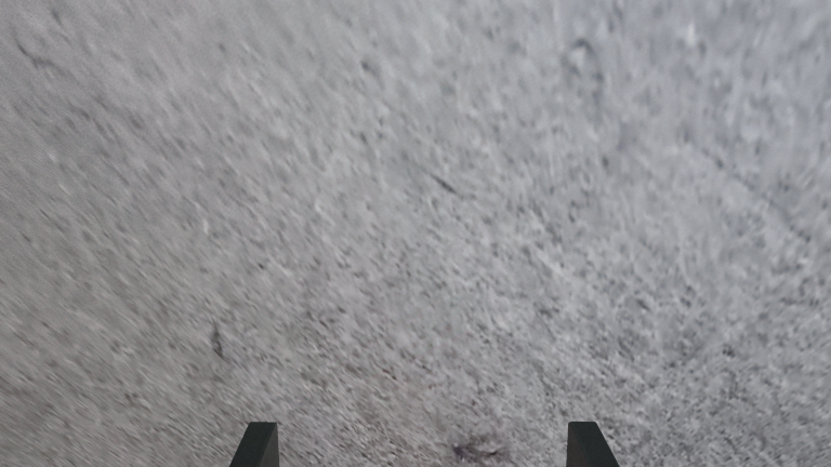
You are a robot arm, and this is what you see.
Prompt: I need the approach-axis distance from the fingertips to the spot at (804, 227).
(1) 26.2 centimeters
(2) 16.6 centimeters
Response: 2

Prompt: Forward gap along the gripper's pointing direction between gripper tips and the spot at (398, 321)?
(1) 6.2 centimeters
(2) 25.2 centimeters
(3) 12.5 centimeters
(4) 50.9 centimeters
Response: 2

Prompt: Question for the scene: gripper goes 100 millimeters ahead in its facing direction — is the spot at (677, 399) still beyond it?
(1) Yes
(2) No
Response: 1

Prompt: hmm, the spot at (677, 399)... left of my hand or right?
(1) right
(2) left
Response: 1

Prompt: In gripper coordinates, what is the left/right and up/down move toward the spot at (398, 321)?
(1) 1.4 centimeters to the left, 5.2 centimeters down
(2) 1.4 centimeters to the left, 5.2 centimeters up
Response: 1

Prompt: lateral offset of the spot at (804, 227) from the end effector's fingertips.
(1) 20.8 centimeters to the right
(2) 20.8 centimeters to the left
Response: 1

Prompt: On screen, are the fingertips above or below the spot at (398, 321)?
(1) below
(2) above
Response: 1

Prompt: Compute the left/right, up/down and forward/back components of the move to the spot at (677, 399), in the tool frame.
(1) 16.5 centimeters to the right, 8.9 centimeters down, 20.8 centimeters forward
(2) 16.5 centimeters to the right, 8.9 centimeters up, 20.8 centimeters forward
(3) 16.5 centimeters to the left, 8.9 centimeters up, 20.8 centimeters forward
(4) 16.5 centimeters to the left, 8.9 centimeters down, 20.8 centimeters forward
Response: 1

